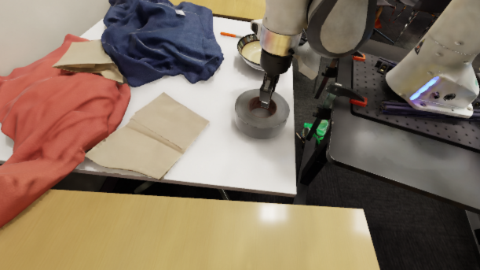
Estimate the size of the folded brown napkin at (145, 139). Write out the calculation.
True size ~ 21.8 cm
Edges: (121, 169), (178, 102)
Apparent size = sqrt((178 - 121)**2 + (169 - 102)**2) = 88 px
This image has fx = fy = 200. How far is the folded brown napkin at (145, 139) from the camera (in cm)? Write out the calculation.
Depth = focal length * true size / apparent size = 200 * 21.8 / 88 = 49.5 cm
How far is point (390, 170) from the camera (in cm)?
43.2
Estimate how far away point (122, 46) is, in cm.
68.2
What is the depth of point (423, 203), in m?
1.23
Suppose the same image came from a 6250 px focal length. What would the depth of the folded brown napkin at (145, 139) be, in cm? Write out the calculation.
Depth = focal length * true size / apparent size = 6250 * 21.8 / 88 = 1548.3 cm
